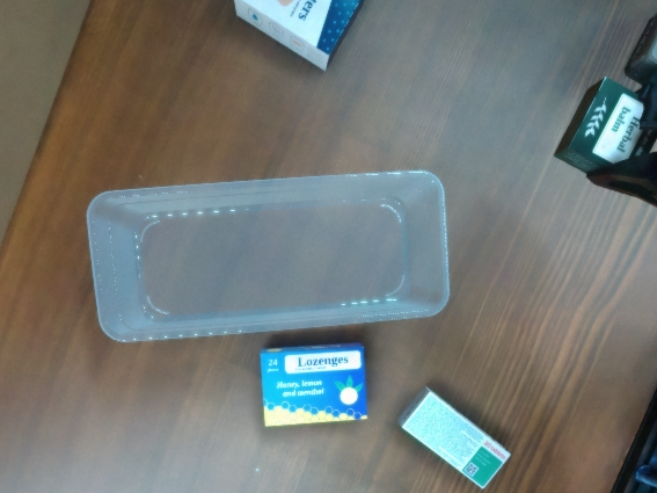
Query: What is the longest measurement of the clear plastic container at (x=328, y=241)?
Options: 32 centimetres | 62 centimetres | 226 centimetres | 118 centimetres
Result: 32 centimetres
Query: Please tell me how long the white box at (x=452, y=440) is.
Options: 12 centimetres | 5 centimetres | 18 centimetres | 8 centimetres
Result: 12 centimetres
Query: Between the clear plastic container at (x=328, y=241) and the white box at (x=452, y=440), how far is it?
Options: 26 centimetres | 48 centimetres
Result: 26 centimetres
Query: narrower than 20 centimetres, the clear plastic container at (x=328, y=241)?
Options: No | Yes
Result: Yes
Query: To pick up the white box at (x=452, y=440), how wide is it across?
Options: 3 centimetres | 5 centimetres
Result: 5 centimetres
